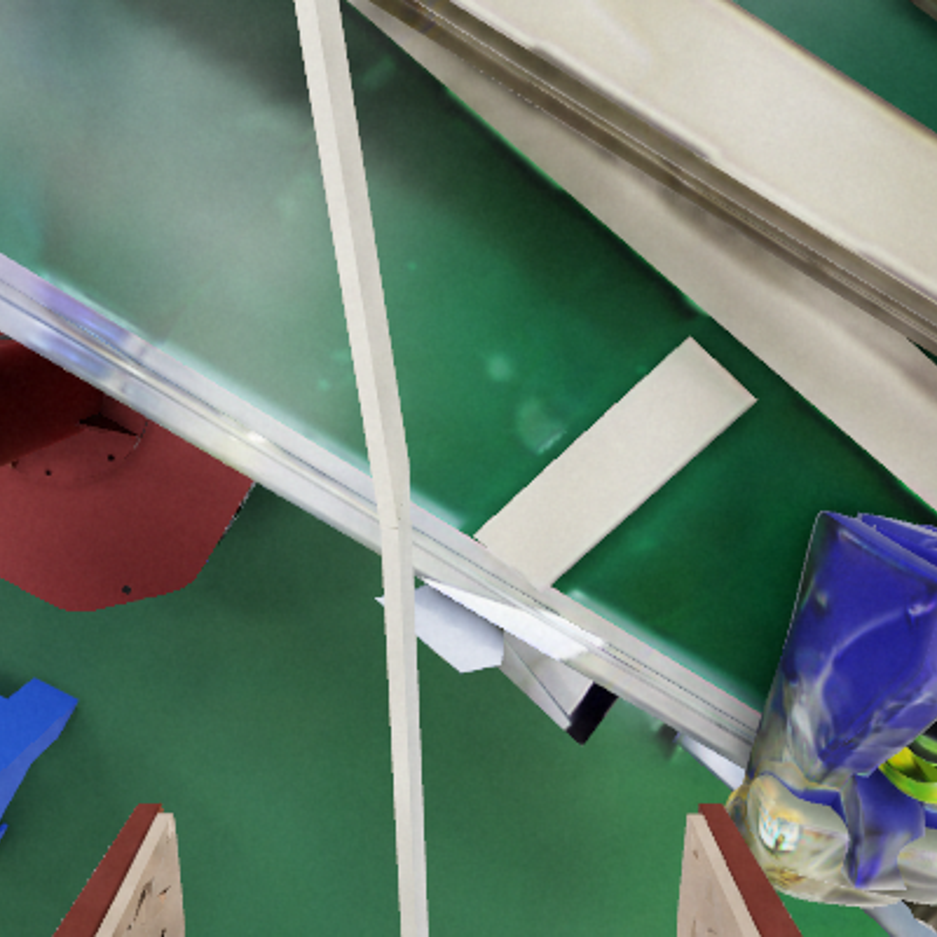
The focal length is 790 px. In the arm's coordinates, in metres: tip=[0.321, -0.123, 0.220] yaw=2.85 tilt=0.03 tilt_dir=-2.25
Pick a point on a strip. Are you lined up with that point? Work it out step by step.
Strip: at (888, 373)
Going straight down, the gripper lands at: (430, 461)
Gap right in the picture ≈ 0.227 m
Gap up in the picture ≈ 0.044 m
Picture right, in the arm's axes = (cos(yaw), sin(yaw)) = (cos(2.85), sin(2.85)) = (-0.958, 0.287)
Picture up, in the arm's axes = (-sin(yaw), cos(yaw)) = (-0.287, -0.958)
Move = gap right · picture right + gap up · picture up = 0.227 · (-0.958, 0.287) + 0.044 · (-0.287, -0.958) = (-0.230, 0.023) m
New position = tip + move = (0.321, -0.123) + (-0.230, 0.023) = (0.091, -0.100) m
Distance to move = √((-0.230)² + 0.023²) = 0.231 m
Lined up (within 0.02 m)? 0.231 ≥ 0.02, so no
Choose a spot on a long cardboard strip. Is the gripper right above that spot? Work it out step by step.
Long cardboard strip: at (364, 340)
Going straight down, the gripper lands at: (430, 461)
Gap right in the picture ≈ -0.010 m
Gap up in the picture ≈ 0.078 m
Picture right, in the arm's axes = (cos(yaw), sin(yaw)) = (cos(2.85), sin(2.85)) = (-0.958, 0.287)
Picture up, in the arm's axes = (-sin(yaw), cos(yaw)) = (-0.287, -0.958)
Move = gap right · picture right + gap up · picture up = -0.010 · (-0.958, 0.287) + 0.078 · (-0.287, -0.958) = (-0.013, -0.078) m
New position = tip + move = (0.321, -0.123) + (-0.013, -0.078) = (0.308, -0.201) m
Distance to move = √((-0.013)² + (-0.078)²) = 0.079 m
Lined up (within 0.02 m)? 0.079 ≥ 0.02, so no
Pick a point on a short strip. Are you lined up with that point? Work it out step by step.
Short strip: at (657, 443)
Going straight down, the gripper lands at: (430, 461)
Gap right in the picture ≈ 0.114 m
Gap up in the picture ≈ 0.009 m
Picture right, in the arm's axes = (cos(yaw), sin(yaw)) = (cos(2.85), sin(2.85)) = (-0.958, 0.287)
Picture up, in the arm's axes = (-sin(yaw), cos(yaw)) = (-0.287, -0.958)
Move = gap right · picture right + gap up · picture up = 0.114 · (-0.958, 0.287) + 0.009 · (-0.287, -0.958) = (-0.112, 0.024) m
New position = tip + move = (0.321, -0.123) + (-0.112, 0.024) = (0.209, -0.099) m
Distance to move = √((-0.112)² + 0.024²) = 0.115 m
Lined up (within 0.02 m)? 0.115 ≥ 0.02, so no
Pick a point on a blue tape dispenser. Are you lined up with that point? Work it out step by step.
Blue tape dispenser: at (844, 783)
Going straight down, the gripper lands at: (430, 461)
Gap right in the picture ≈ 0.200 m
Gap up in the picture ≈ -0.148 m
Picture right, in the arm's axes = (cos(yaw), sin(yaw)) = (cos(2.85), sin(2.85)) = (-0.958, 0.287)
Picture up, in the arm's axes = (-sin(yaw), cos(yaw)) = (-0.287, -0.958)
Move = gap right · picture right + gap up · picture up = 0.200 · (-0.958, 0.287) + (-0.148) · (-0.287, -0.958) = (-0.149, 0.199) m
New position = tip + move = (0.321, -0.123) + (-0.149, 0.199) = (0.172, 0.076) m
Distance to move = √((-0.149)² + 0.199²) = 0.249 m
Lined up (within 0.02 m)? 0.249 ≥ 0.02, so no
